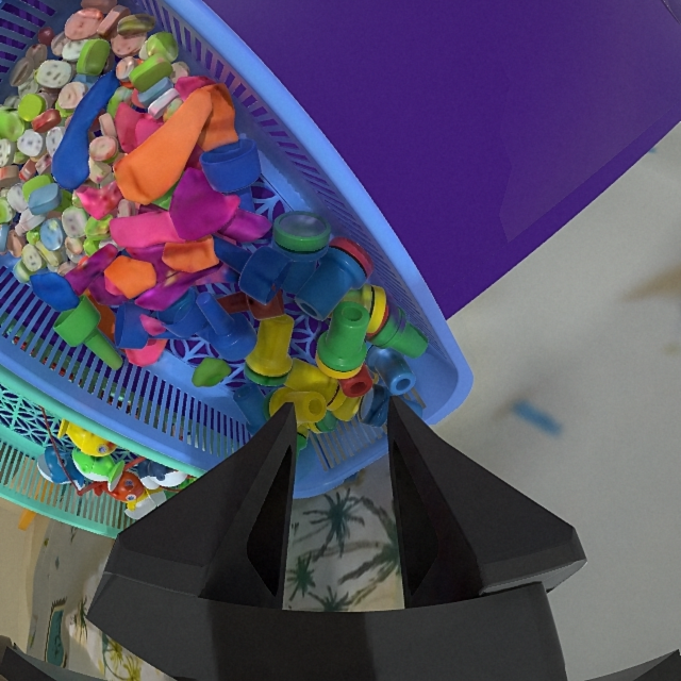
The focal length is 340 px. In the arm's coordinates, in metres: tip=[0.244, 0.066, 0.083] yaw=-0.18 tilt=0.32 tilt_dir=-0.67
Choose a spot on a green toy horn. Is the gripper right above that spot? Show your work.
Green toy horn: at (347, 356)
Where the gripper would land: (302, 309)
Gap right in the image ≈ 0.012 m
Gap up in the image ≈ -0.006 m
Image right, in the arm's axes = (cos(yaw), sin(yaw)) = (cos(-0.18), sin(-0.18)) = (0.984, -0.179)
Image up, in the arm's axes = (-sin(yaw), cos(yaw)) = (0.179, 0.984)
Move = gap right · image right + gap up · image up = 0.012 · (0.984, -0.179) + (-0.006) · (0.179, 0.984) = (0.011, -0.008) m
Goal = tip + move = (0.244, 0.066) + (0.011, -0.008) = (0.255, 0.058) m
Distance to move = √(0.011² + (-0.008)²) = 0.014 m
Lined up (within 0.02 m)? 0.014 < 0.02, so yes
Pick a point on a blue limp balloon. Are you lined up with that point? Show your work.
Blue limp balloon: at (68, 164)
Where the gripper would land: (302, 309)
Gap right in the image ≈ -0.079 m
Gap up in the image ≈ 0.090 m
Image right, in the arm's axes = (cos(yaw), sin(yaw)) = (cos(-0.18), sin(-0.18)) = (0.984, -0.179)
Image up, in the arm's axes = (-sin(yaw), cos(yaw)) = (0.179, 0.984)
Move = gap right · image right + gap up · image up = -0.079 · (0.984, -0.179) + 0.090 · (0.179, 0.984) = (-0.062, 0.103) m
Goal = tip + move = (0.244, 0.066) + (-0.062, 0.103) = (0.182, 0.169) m
Distance to move = √((-0.062)² + 0.103²) = 0.120 m
Lined up (within 0.02 m)? 0.120 ≥ 0.02, so no
